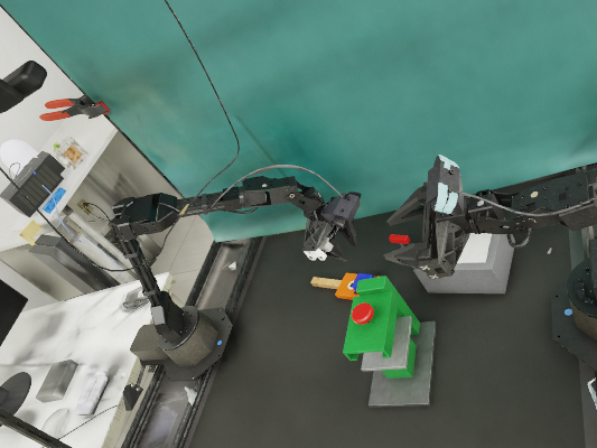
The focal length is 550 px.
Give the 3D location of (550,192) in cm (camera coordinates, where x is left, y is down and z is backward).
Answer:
(-33.2, -4.2, -72.2)

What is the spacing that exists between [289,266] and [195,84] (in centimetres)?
51.9

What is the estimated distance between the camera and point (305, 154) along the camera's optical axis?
135.1 cm

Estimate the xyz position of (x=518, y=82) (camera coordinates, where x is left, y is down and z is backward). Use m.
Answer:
(-0.426, -0.275, -1.063)

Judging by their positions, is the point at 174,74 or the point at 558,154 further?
the point at 174,74

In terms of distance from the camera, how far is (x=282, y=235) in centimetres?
156.4

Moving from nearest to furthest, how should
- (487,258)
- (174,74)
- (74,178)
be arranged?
(487,258) → (174,74) → (74,178)

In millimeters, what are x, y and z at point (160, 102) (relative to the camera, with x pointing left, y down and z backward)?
(339, -299, -1349)

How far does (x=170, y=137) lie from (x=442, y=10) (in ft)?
2.486

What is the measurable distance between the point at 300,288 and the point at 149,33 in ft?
2.261

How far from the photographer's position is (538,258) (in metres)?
1.064

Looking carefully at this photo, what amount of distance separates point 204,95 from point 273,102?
17.2cm

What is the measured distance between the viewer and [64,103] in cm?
147.8

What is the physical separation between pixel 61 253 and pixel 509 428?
1757mm

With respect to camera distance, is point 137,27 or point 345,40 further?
point 137,27

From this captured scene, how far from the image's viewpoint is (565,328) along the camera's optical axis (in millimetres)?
898

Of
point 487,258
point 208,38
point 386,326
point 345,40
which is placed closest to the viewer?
point 386,326

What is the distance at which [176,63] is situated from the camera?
124.3 cm

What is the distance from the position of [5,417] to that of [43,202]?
1.794 meters

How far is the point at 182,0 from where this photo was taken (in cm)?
111.5

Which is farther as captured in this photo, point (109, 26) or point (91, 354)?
point (91, 354)

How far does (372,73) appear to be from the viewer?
1134 millimetres

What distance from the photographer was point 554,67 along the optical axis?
102.3 centimetres
